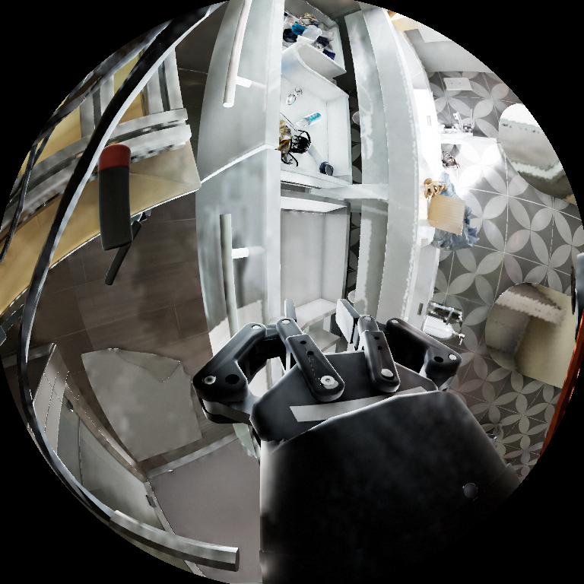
[INFO] range to the mat near (153, 382): 84.7 cm.
[INFO] range to the box near (446, 217): 35.9 cm.
[INFO] range to the surface at (200, 379): 7.5 cm.
[INFO] range to the surface at (304, 157): 42.7 cm.
[INFO] range to the surface at (217, 302): 34.4 cm.
[INFO] range to the surface at (284, 115): 35.2 cm.
[INFO] camera-to-surface at (192, 411) distance: 104.9 cm.
